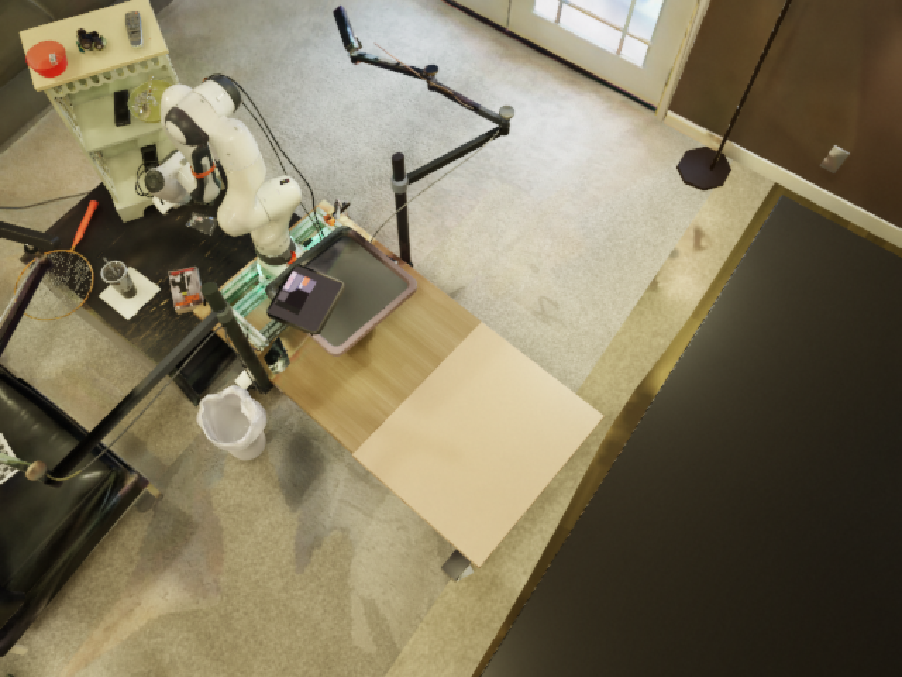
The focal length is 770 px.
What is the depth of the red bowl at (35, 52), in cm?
240.2
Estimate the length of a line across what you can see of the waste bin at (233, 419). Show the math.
Actual size ≈ 21.6 cm
Opposite edges: (213, 444), (256, 401)
Size in pixels = sqrt((256 - 213)^2 + (444 - 401)^2) = 61 px
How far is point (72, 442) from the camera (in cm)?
270.2
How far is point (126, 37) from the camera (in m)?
2.476
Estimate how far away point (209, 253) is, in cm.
300.3
